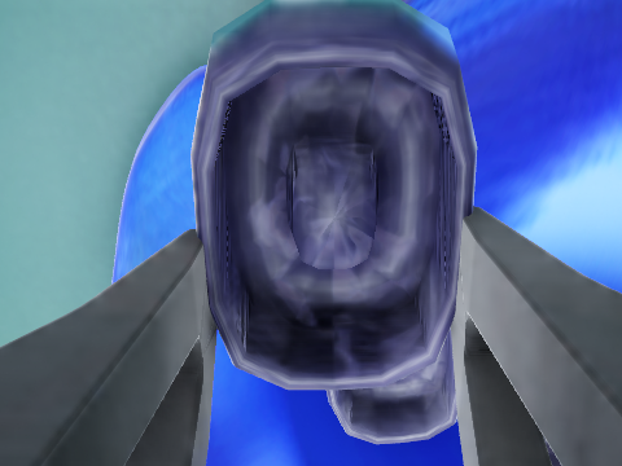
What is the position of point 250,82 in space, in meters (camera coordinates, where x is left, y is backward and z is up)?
(0.006, -0.103, 0.016)

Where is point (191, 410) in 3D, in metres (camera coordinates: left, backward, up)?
(0.013, -0.112, -0.020)

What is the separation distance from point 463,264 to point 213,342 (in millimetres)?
33

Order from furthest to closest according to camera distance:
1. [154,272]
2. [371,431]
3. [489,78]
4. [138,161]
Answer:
[371,431] → [138,161] → [489,78] → [154,272]

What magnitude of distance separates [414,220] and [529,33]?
7.3cm

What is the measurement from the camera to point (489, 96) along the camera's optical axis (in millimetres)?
189

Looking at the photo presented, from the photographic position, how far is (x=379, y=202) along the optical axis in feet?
0.402

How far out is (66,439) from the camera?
6.5cm

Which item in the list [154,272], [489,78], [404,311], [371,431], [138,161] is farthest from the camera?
[371,431]

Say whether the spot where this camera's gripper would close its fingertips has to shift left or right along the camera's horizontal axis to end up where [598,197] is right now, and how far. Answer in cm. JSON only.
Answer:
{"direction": "right", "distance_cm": 5.8}

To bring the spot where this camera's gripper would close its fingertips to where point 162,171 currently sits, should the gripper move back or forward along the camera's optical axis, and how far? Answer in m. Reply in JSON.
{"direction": "forward", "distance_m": 0.079}

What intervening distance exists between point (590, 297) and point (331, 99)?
44 mm

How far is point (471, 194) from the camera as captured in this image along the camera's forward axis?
4.40 inches

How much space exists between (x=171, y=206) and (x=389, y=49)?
4.54 inches

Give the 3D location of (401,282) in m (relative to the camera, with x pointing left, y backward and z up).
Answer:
(-0.012, -0.130, -0.006)

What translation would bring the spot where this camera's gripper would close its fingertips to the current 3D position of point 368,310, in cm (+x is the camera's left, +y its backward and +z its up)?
(-0.5, -0.7, -0.7)

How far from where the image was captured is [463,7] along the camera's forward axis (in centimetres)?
18.2

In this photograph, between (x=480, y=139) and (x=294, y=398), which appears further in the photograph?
(x=294, y=398)

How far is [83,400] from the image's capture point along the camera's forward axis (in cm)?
6.9

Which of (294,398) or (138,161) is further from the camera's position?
(294,398)

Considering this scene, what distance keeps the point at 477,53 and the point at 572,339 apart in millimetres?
121

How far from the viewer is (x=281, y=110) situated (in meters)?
0.115

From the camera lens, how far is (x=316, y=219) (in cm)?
11.8

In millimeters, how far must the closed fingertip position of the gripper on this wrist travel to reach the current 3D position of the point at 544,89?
80

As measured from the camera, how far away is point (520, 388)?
0.280ft

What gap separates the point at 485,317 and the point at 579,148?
0.106 metres

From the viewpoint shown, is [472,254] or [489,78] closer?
[472,254]
